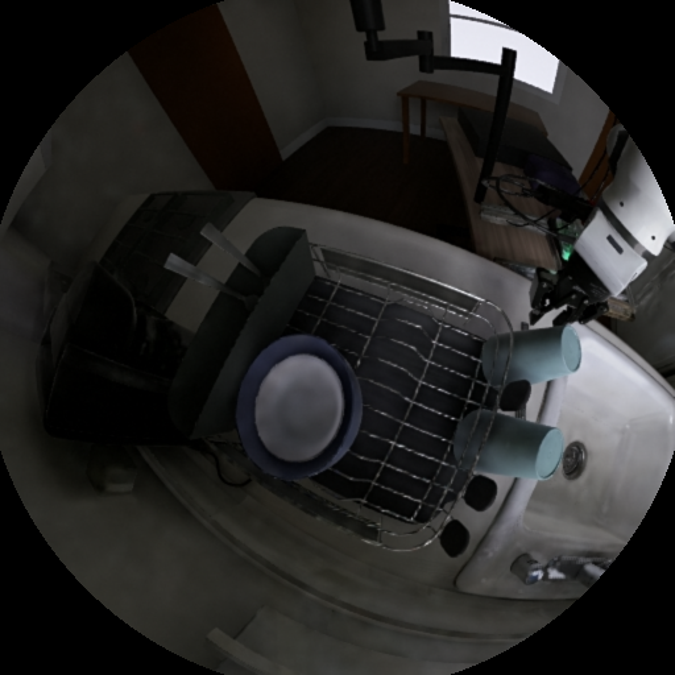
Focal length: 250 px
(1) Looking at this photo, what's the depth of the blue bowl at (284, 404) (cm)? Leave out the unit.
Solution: 32.8
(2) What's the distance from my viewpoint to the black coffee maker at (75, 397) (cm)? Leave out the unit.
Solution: 14.6
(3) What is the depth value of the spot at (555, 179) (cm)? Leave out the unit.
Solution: 45.5
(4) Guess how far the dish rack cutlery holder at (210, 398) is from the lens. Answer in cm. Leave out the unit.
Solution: 25.5
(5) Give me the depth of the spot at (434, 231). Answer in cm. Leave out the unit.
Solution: 154.1
